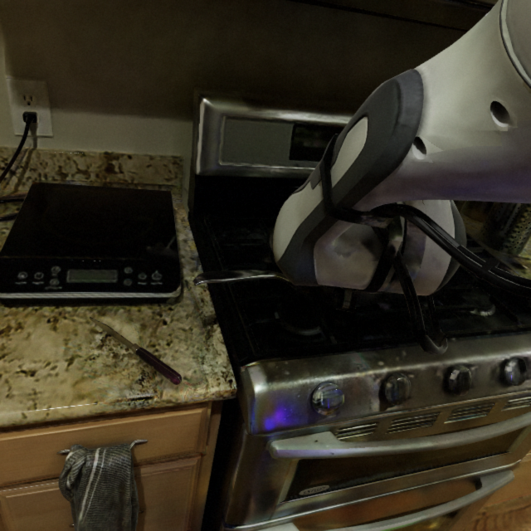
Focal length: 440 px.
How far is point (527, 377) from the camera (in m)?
0.803
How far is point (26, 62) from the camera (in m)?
0.895
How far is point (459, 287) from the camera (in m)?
0.940
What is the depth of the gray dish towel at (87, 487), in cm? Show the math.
True size: about 11.3 cm
Edges: (58, 488), (136, 486)
Size in the image = sqrt((136 - 58)^2 + (488 - 486)^2) = 78 px
Distance from the camera = focal length * true size / size in the image = 440 * 11.3 / 78 = 63.7 cm
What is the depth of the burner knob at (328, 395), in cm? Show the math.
True size: about 5.0 cm
Edges: (315, 409), (338, 386)
Size in the image = sqrt((338 - 315)^2 + (409 - 386)^2) = 33 px
Distance from the camera = focal length * true size / size in the image = 440 * 5.0 / 33 = 66.7 cm
